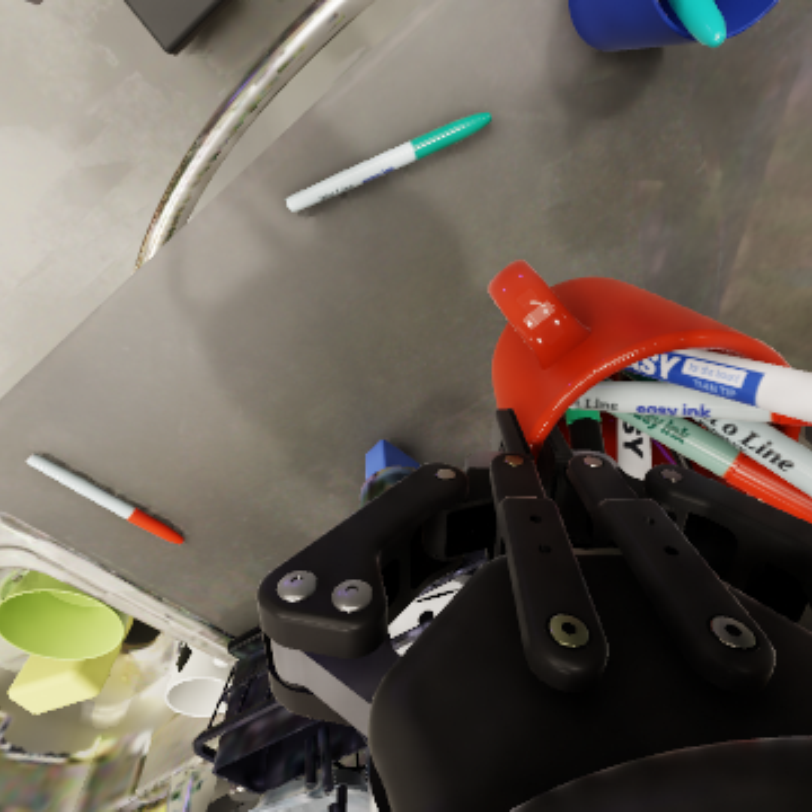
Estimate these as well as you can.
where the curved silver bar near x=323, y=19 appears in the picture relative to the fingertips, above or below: above
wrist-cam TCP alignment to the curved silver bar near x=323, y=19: 0.107 m left, 0.197 m up
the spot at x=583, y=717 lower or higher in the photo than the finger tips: lower
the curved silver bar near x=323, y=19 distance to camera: 0.352 m
